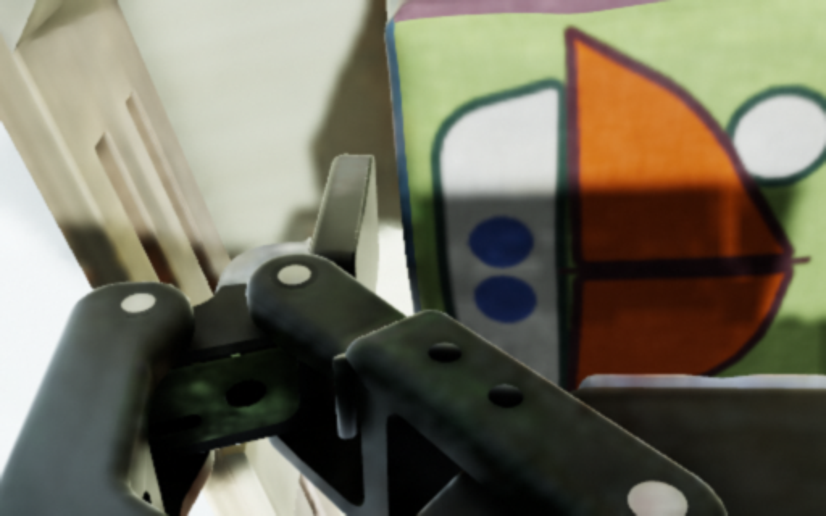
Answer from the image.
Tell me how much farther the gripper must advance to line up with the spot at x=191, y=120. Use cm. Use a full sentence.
In the pointing direction, the distance still to close between the jaws and the spot at x=191, y=120 is 4.1 centimetres.
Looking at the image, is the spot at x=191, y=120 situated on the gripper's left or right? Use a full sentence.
The spot at x=191, y=120 lies to the gripper's left.
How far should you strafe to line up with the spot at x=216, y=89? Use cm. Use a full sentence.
Lining my fingers up with the spot at x=216, y=89 takes a sideways move of 8.2 centimetres left.
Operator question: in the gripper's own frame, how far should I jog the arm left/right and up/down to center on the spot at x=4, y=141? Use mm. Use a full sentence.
To center the spot at x=4, y=141 on the tool axis, the gripper moves 136 millimetres left and 16 millimetres down.
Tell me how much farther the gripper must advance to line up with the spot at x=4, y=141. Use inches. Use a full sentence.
Along the gripper's pointing direction, the spot at x=4, y=141 lies ahead of the fingertips by 1.8 inches.
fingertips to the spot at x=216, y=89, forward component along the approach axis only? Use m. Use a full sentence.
Counting only the direction the gripper points, the spot at x=216, y=89 is ahead of the jaw tips by 0.041 metres.
